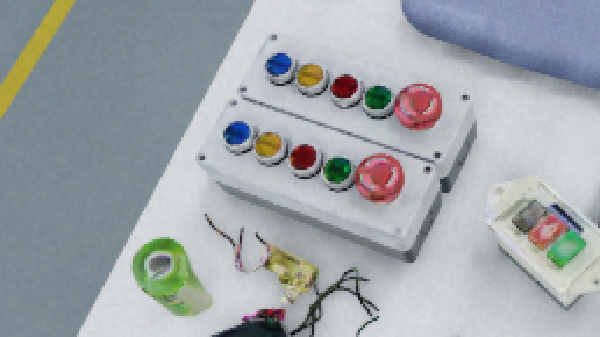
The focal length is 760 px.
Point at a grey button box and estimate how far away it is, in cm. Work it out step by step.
Pixel: (354, 91)
Edge pixels: (260, 51), (470, 148)
Size in the image = sqrt((470 - 260)^2 + (148 - 51)^2) = 231 px
Actual size: about 21.1 cm
Depth = focal length * actual size / size in the image = 760 * 21.1 / 231 = 69.4 cm
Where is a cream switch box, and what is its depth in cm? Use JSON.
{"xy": [556, 226], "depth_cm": 57.3}
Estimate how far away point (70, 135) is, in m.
1.738
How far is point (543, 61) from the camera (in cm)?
67.7
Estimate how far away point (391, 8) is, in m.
0.762
